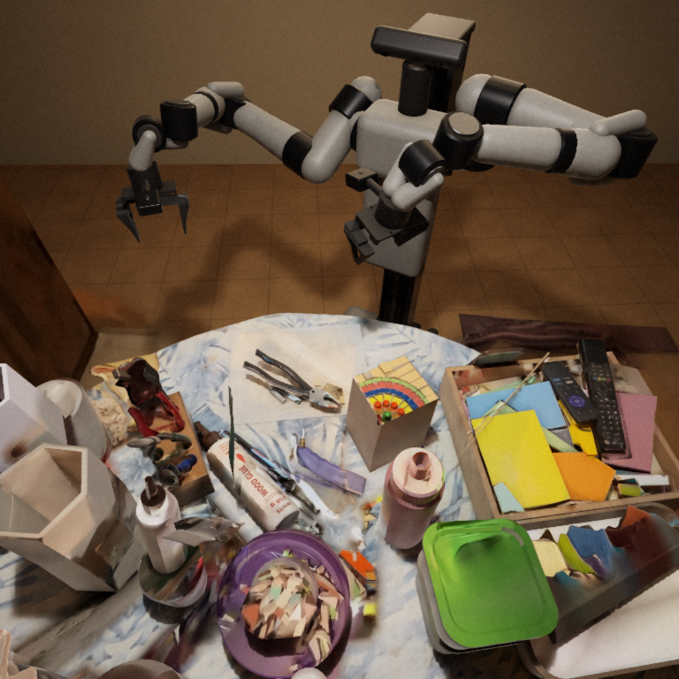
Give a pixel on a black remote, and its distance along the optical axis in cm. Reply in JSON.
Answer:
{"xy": [608, 417], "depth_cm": 81.4}

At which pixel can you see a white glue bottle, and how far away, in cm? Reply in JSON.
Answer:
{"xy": [262, 502], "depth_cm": 75.6}

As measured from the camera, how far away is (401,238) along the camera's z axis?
80.0cm

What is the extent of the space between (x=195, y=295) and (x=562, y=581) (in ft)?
6.21

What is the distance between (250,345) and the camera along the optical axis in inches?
40.51

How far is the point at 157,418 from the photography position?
0.83 meters

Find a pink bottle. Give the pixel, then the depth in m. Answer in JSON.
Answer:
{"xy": [404, 531], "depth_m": 0.694}

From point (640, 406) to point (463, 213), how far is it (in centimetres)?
195.3

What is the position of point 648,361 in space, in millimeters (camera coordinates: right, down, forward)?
(1284, 90, 1985)

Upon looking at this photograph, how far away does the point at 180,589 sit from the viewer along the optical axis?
0.65 metres

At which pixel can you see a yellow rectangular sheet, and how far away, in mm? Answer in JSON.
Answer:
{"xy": [508, 440], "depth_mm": 800}

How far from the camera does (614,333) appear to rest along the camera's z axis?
2034 mm

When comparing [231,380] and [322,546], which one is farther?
[231,380]

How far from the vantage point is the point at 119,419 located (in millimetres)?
902

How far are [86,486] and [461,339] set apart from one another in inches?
66.84

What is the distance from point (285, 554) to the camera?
696 millimetres

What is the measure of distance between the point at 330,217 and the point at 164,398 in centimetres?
196.3

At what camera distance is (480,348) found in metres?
2.02

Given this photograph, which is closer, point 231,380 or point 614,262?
point 231,380

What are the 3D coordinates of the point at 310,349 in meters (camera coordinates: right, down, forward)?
(-0.062, 0.022, 1.024)

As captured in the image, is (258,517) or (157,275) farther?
(157,275)
